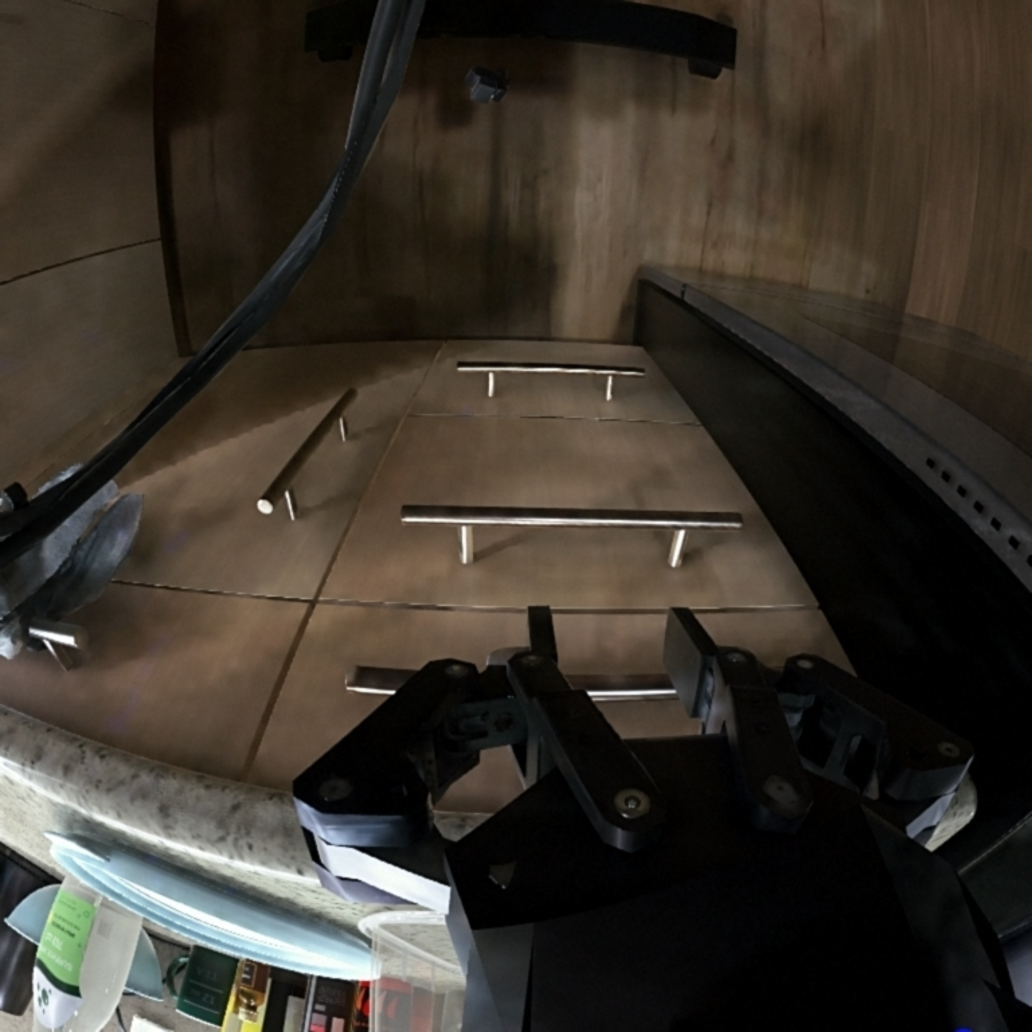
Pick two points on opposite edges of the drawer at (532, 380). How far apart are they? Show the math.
Real span ≈ 30.4 cm
Edges: (427, 377), (671, 385)
Apparent span = √((671 − 427)² + (385 − 377)²) = 244 px
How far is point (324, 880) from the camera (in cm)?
7.7
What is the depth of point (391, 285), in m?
0.82
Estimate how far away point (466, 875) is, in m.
0.07
